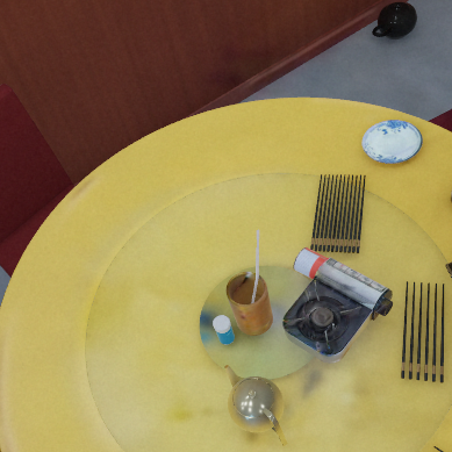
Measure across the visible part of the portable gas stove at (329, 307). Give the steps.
Real size: about 23.9 cm
Opposite edges: (306, 351), (351, 268)
Size in pixels = sqrt((351 - 306)^2 + (351 - 268)^2) = 94 px
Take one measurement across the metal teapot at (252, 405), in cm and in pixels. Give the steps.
Real size: about 12.9 cm
Opposite edges: (227, 408), (283, 402)
Size in pixels = sqrt((283 - 227)^2 + (408 - 402)^2) = 56 px
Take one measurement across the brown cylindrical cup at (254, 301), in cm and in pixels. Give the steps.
Real size: about 9.6 cm
Opposite edges: (232, 309), (269, 297)
Size in pixels = sqrt((269 - 232)^2 + (309 - 297)^2) = 39 px
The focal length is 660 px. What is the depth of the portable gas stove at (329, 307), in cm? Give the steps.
Distance = focal length * real size / size in pixels = 660 * 23.9 / 94 = 167.8 cm
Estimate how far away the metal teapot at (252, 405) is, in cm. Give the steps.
Distance = focal length * real size / size in pixels = 660 * 12.9 / 56 = 152.0 cm
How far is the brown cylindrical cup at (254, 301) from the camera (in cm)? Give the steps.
Distance = focal length * real size / size in pixels = 660 * 9.6 / 39 = 162.5 cm
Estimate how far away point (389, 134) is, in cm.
196.8
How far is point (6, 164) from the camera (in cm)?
237.7
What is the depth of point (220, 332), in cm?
167.4
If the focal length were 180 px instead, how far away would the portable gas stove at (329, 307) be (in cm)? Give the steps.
Distance = focal length * real size / size in pixels = 180 * 23.9 / 94 = 45.8 cm
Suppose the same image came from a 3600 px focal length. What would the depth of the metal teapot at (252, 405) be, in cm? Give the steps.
Distance = focal length * real size / size in pixels = 3600 * 12.9 / 56 = 829.3 cm
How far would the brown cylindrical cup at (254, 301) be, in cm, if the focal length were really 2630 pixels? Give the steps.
Distance = focal length * real size / size in pixels = 2630 * 9.6 / 39 = 647.4 cm
